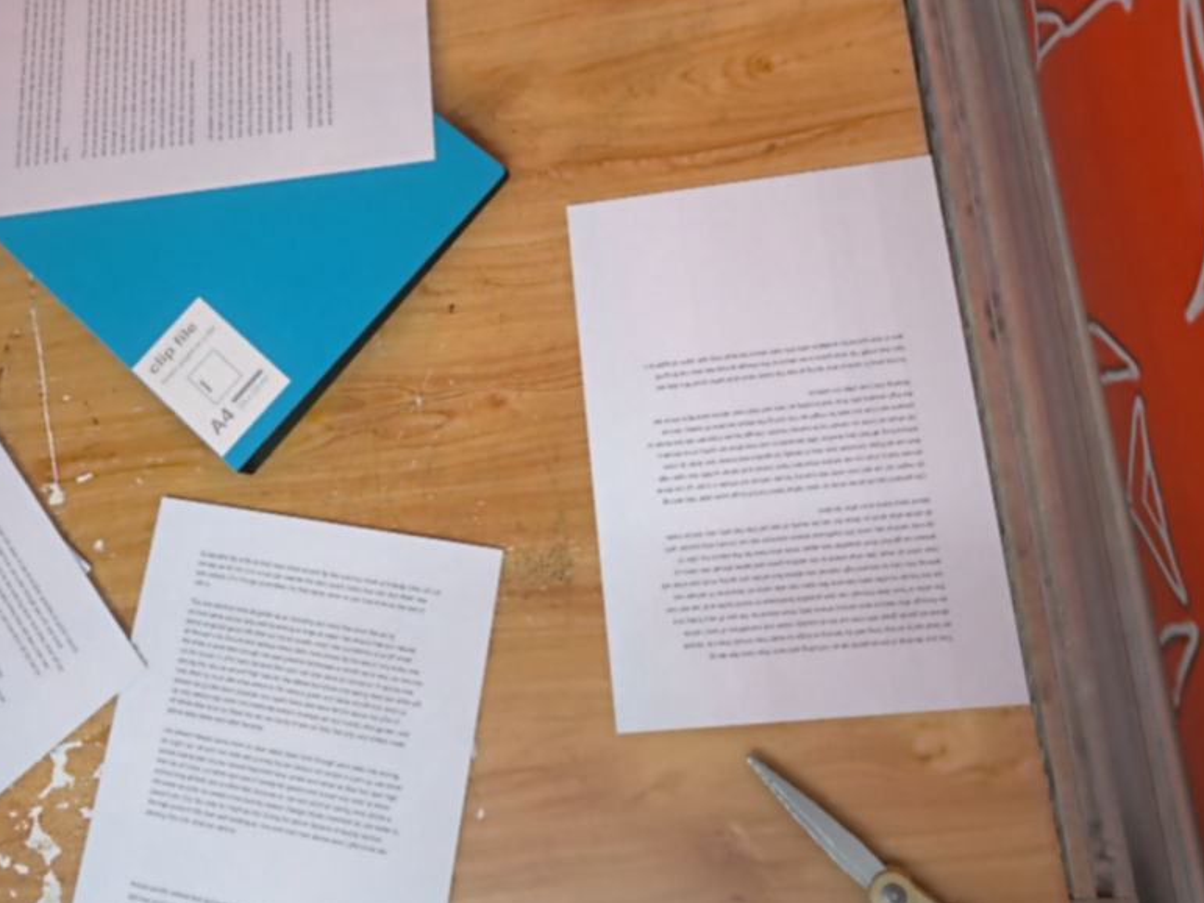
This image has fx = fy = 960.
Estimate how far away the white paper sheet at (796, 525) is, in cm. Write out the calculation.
Actual size ≈ 29.6 cm
Opposite edges: (748, 181), (823, 718)
Size in the image = √((823 - 748)² + (718 - 181)²) = 542 px
Distance from the camera = focal length · actual size / size in the image = 960 · 29.6 / 542 = 52.4 cm
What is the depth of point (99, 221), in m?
0.591
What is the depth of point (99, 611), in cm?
55.9
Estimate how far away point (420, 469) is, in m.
0.553
